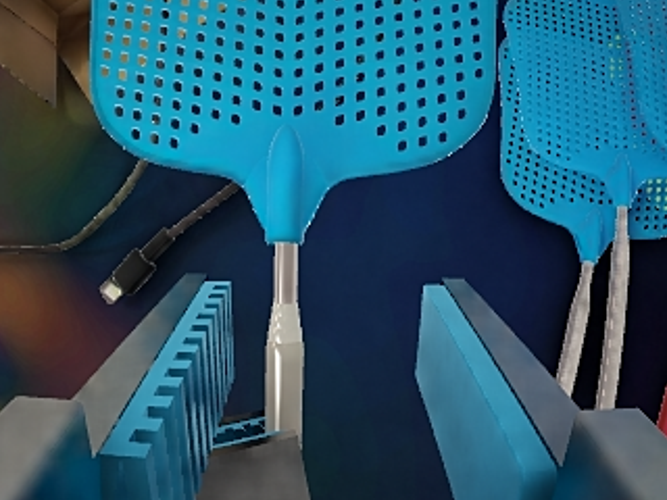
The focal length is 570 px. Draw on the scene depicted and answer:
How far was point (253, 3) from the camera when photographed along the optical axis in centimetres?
12.2

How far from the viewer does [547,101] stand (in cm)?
24.7

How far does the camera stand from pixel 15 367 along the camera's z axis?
29.8 centimetres

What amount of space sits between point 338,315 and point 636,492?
0.758 ft

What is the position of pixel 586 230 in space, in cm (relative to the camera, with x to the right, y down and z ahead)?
(10.9, -1.1, 23.1)

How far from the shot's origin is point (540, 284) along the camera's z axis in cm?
24.0

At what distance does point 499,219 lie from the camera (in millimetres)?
251

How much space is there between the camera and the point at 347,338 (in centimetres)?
25.5

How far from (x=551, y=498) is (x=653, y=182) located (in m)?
0.234

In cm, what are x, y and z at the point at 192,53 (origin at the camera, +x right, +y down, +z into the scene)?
(-3.0, -4.5, 12.0)

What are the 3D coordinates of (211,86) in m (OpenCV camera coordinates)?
(-0.026, -0.036, 0.120)

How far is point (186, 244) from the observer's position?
286mm

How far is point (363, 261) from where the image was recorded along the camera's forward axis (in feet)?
0.858

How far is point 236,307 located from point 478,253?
116 millimetres

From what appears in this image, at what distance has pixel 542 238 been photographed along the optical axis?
0.244 m
